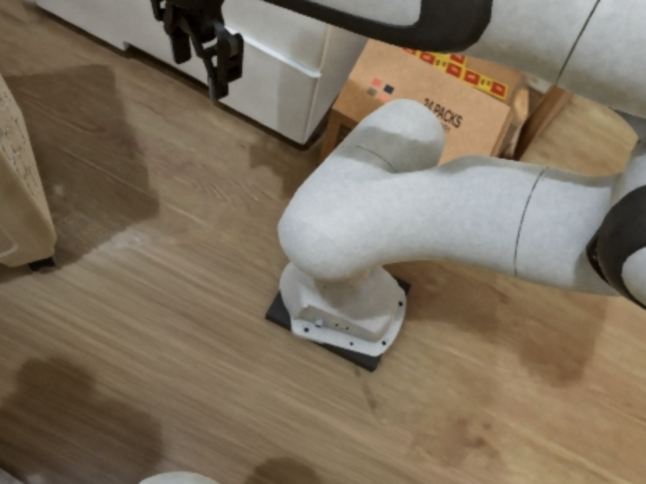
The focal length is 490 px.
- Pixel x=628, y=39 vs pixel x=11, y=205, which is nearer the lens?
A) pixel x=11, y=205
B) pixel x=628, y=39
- B) pixel x=628, y=39
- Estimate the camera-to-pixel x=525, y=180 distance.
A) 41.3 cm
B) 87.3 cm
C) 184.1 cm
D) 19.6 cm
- A) 41.3 cm
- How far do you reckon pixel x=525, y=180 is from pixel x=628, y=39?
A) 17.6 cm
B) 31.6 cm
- A) 17.6 cm
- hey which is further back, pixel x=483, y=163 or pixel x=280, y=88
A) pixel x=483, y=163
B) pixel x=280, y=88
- B) pixel x=280, y=88
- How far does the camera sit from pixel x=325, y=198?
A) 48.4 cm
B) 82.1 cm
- A) 48.4 cm
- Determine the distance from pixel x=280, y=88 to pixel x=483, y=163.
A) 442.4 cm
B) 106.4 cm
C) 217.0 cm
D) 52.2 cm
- D) 52.2 cm
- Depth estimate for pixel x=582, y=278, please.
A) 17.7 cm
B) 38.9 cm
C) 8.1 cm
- B) 38.9 cm
